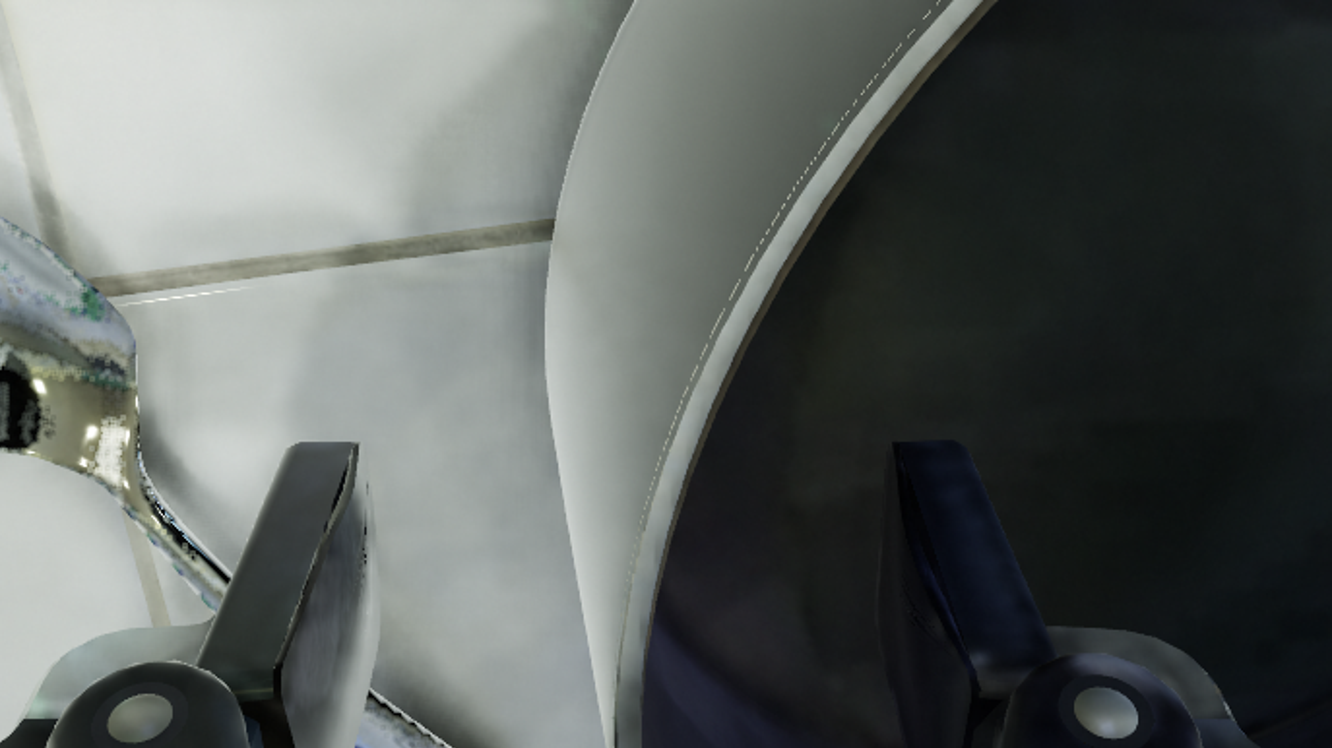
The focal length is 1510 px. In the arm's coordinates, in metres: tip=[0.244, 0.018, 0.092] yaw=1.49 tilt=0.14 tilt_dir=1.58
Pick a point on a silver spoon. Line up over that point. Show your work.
Silver spoon: at (22, 373)
Where the gripper would land: (566, 294)
Offset right in the picture ≈ -0.070 m
Offset up in the picture ≈ -0.010 m
Picture right, in the arm's axes = (cos(yaw), sin(yaw)) = (cos(1.49), sin(1.49)) = (0.081, 0.997)
Picture up, in the arm's axes = (-sin(yaw), cos(yaw)) = (-0.997, 0.081)
Move = offset right × picture right + offset up × picture up = -0.070 × (0.081, 0.997) + (-0.010) × (-0.997, 0.081) = (0.004, -0.071) m
Goal = tip + move = (0.244, 0.018) + (0.004, -0.071) = (0.248, -0.053) m
Distance to move = √(0.004² + (-0.071)²) = 0.071 m
Lined up before moving (within 0.02 m)? 0.071 ≥ 0.02, so no
